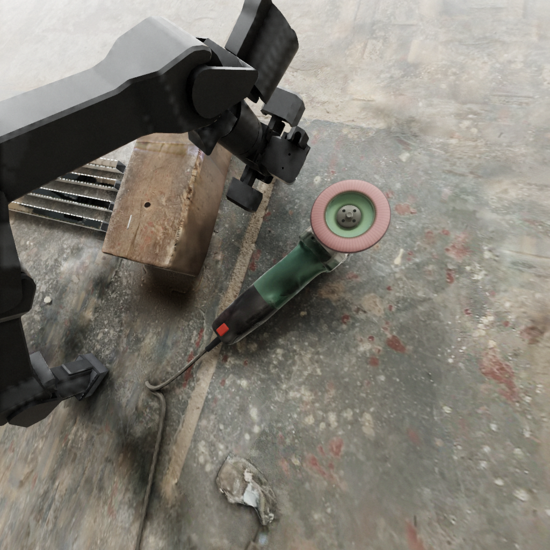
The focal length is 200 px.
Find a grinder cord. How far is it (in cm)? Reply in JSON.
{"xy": [162, 398], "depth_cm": 38.9}
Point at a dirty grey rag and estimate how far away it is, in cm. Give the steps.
Position in the image: (237, 469)
Edge pixels: (236, 502), (262, 474)
Size in the image = sqrt((262 - 236)**2 + (502 - 474)**2) = 38 px
Real size ~ 6.6 cm
Depth = focal length * real size / size in the image = 200 * 6.6 / 38 = 34.7 cm
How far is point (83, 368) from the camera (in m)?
0.388
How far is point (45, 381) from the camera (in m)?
0.304
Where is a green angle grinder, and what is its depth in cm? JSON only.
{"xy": [329, 239], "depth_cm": 27.6}
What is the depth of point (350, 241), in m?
0.270
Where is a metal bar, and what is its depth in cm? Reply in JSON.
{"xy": [62, 194], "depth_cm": 49.0}
